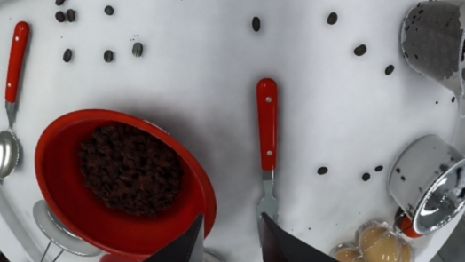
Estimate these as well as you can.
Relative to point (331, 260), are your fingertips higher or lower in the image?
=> Higher
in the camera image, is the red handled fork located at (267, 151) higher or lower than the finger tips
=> Higher
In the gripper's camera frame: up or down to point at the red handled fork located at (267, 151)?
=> Up
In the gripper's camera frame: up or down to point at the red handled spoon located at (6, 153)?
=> Up
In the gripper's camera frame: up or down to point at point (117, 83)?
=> Up
